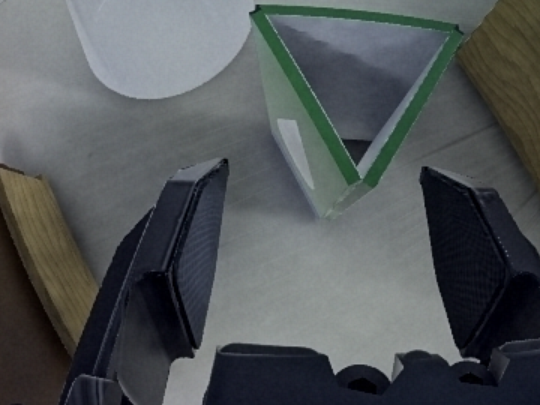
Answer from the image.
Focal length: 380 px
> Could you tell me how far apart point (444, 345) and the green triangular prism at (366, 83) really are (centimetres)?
12 cm
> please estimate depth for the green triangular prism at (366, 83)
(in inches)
4 in
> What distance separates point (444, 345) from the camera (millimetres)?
149 mm
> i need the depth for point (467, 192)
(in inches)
3 in
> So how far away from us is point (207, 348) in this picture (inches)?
6 in
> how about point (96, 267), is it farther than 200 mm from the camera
Nope
